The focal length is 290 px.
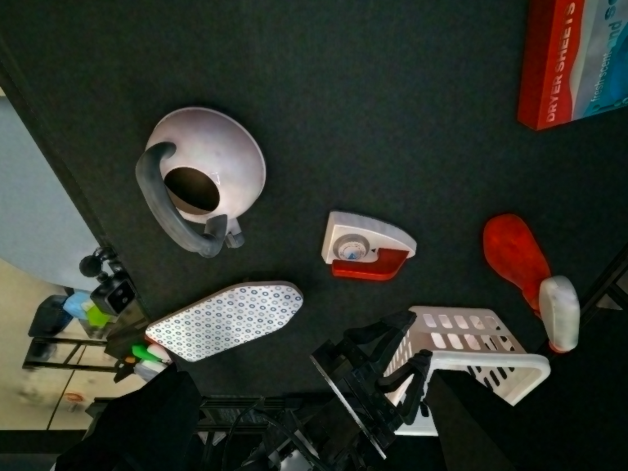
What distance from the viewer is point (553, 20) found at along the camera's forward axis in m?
0.22

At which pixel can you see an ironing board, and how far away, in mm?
(198, 340), 492 mm

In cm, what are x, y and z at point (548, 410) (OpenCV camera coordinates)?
(46.8, 35.0, 57.7)

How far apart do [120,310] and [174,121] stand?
31.8 centimetres

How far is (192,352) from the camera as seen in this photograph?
516 mm

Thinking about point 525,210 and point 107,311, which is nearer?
point 525,210

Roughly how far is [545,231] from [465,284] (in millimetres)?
129

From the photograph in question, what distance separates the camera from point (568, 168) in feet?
1.08

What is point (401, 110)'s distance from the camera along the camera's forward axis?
11.58 inches

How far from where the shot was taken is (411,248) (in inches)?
14.78

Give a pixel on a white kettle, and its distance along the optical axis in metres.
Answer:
[177, 159], 0.258 metres

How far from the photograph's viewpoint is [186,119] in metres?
0.27

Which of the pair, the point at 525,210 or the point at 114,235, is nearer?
the point at 525,210

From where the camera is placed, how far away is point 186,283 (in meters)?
0.46

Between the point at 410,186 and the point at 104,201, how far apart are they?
38.2 centimetres

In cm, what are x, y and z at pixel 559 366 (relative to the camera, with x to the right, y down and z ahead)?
(46.8, 25.0, 55.1)

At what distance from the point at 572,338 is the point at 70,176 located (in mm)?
583

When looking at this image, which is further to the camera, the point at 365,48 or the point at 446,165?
the point at 446,165

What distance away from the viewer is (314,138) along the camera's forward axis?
1.026ft
